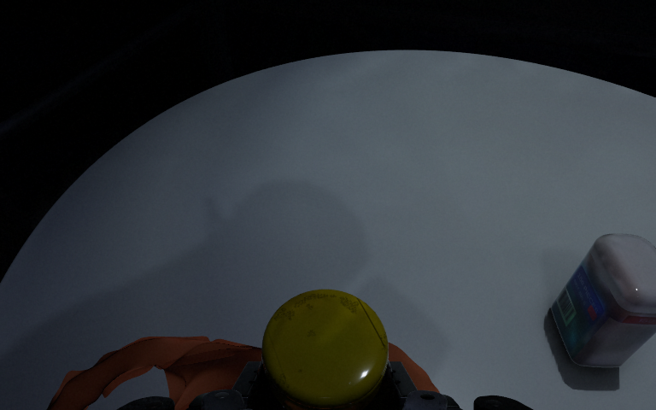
does the white container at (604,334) fall within 4 inches of gripper tips
No.
